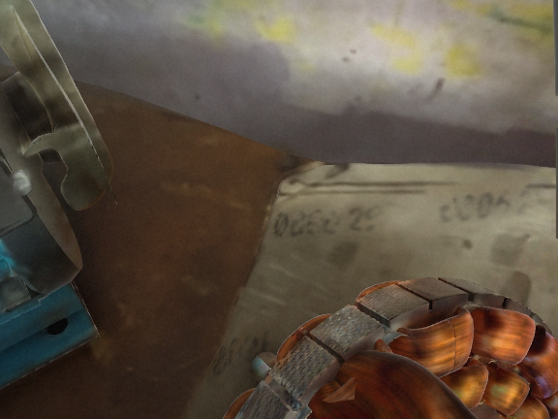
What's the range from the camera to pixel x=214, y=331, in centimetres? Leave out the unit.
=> 26.7
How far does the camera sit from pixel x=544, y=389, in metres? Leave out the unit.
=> 0.173
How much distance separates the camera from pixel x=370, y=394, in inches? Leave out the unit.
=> 5.1
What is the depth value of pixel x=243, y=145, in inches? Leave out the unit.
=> 12.7
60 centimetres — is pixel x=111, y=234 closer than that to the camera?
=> Yes
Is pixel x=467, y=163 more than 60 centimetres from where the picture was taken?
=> No
